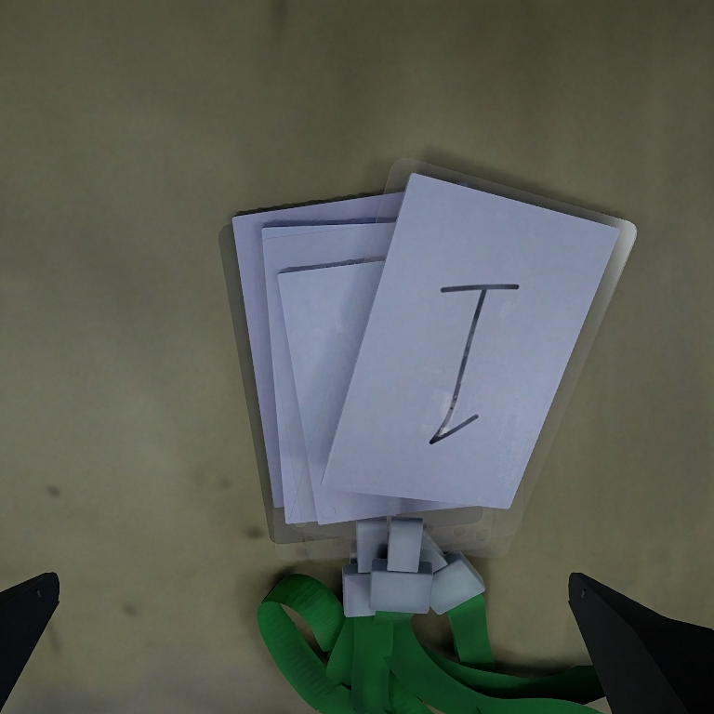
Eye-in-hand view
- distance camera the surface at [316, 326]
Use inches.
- It's roughly 8.4 inches from the lens.
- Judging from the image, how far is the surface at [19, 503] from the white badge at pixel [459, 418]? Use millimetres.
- Roughly 152 millimetres in a straight line.
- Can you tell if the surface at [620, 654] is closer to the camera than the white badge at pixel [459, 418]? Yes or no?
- yes
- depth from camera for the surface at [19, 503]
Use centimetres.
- Estimated at 24.6 centimetres.
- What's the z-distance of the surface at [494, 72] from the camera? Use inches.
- Maybe 7.6 inches.
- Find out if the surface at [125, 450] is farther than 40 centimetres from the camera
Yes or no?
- no
